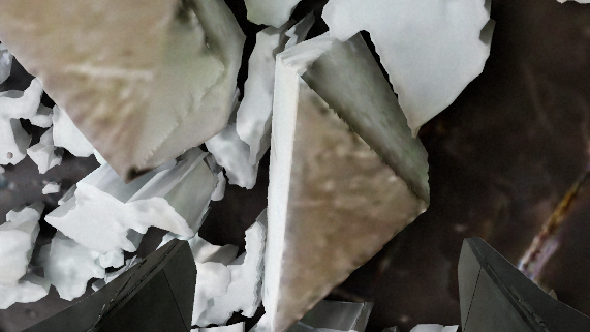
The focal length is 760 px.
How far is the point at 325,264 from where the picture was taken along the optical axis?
0.622 ft

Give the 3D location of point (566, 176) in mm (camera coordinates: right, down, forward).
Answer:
(77, 3, 209)

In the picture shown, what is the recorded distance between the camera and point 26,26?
0.174m

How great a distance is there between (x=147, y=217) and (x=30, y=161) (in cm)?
5.4

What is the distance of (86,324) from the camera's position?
3.91 inches

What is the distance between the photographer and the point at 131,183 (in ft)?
0.631

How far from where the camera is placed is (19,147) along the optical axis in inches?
8.32

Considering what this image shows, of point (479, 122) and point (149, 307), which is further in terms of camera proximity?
point (479, 122)

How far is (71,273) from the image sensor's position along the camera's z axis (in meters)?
0.222

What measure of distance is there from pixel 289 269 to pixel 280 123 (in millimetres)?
36

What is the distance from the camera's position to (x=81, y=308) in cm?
10.6

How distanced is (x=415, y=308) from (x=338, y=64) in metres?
0.082

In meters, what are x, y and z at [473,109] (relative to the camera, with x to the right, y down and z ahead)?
(0.049, -0.016, 0.207)

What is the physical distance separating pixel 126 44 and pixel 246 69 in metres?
0.040

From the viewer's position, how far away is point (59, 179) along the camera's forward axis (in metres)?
0.224

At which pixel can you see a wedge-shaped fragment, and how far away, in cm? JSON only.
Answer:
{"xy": [336, 213], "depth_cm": 18.4}

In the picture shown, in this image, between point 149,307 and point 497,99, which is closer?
point 149,307
